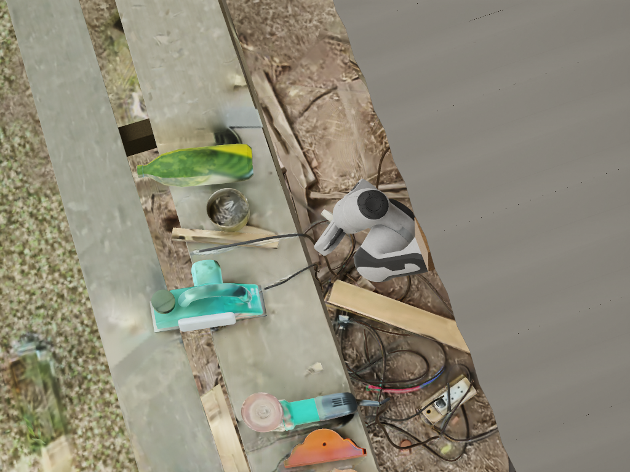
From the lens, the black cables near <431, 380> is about 4.15 m away.
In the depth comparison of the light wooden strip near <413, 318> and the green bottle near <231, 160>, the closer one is the green bottle.
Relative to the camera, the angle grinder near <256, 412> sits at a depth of 3.27 m.
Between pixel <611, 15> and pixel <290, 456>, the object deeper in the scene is pixel <290, 456>.
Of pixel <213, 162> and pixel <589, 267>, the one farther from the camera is pixel <213, 162>.
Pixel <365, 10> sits 1.81 m from the camera.
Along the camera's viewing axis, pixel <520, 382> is 1.63 m out.
